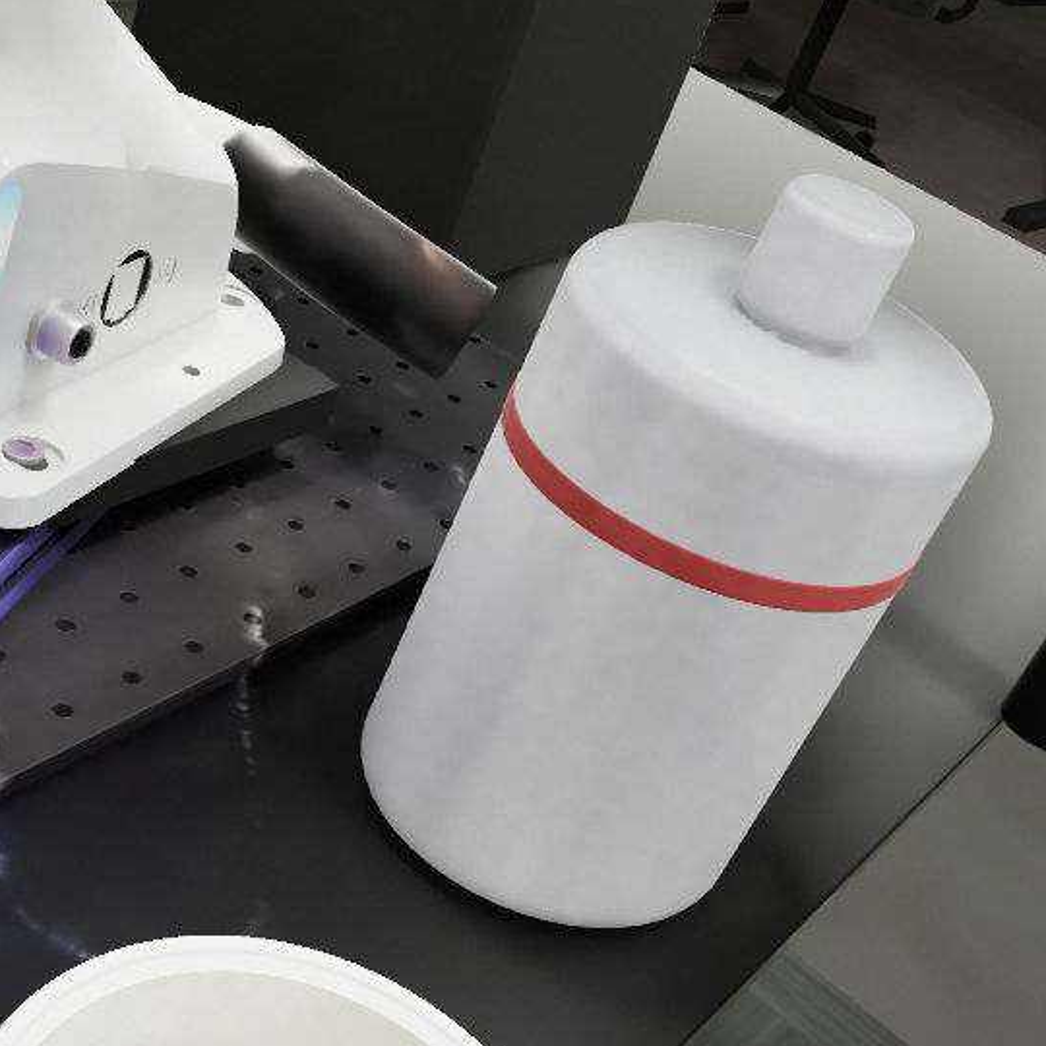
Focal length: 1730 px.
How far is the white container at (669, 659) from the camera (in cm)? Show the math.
True size ≈ 19.5 cm
Edge pixels: (457, 883), (875, 193)
Size in pixels = √((875 - 457)² + (883 - 193)²) = 807 px
Distance = focal length × true size / size in pixels = 1730 × 19.5 / 807 = 41.8 cm
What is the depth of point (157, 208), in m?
0.473
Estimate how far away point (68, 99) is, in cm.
42.2
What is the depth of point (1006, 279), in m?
1.033
